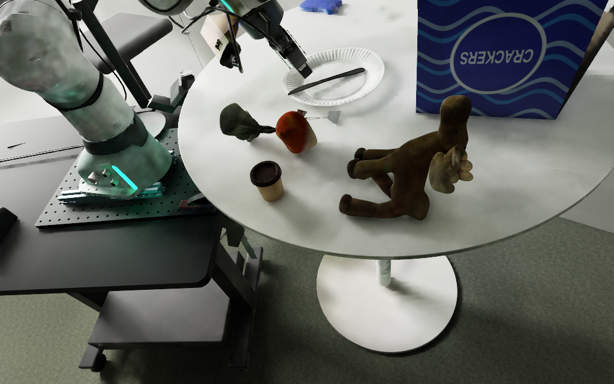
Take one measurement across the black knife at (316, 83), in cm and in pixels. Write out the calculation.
Actual span ≈ 18.0 cm
Edge pixels: (289, 92), (364, 68)
Span in the image = √((364 − 289)² + (92 − 68)²) = 79 px
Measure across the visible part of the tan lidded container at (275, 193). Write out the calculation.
Actual span ≈ 3.9 cm
Edge pixels: (261, 195), (283, 187)
Span in the image = √((283 − 261)² + (195 − 187)²) = 23 px
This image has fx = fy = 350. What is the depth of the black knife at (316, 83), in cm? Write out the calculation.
Distance from the camera = focal length × actual span ÷ span in the image = 350 × 18.0 ÷ 79 = 79.7 cm
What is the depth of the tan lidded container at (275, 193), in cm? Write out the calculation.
Distance from the camera = focal length × actual span ÷ span in the image = 350 × 3.9 ÷ 23 = 59.3 cm
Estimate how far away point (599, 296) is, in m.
1.390
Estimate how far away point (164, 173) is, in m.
0.811
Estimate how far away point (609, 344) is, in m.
1.280
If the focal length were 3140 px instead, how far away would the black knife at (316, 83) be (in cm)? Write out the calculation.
Distance from the camera = focal length × actual span ÷ span in the image = 3140 × 18.0 ÷ 79 = 715.4 cm
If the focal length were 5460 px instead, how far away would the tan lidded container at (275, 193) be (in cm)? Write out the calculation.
Distance from the camera = focal length × actual span ÷ span in the image = 5460 × 3.9 ÷ 23 = 925.8 cm
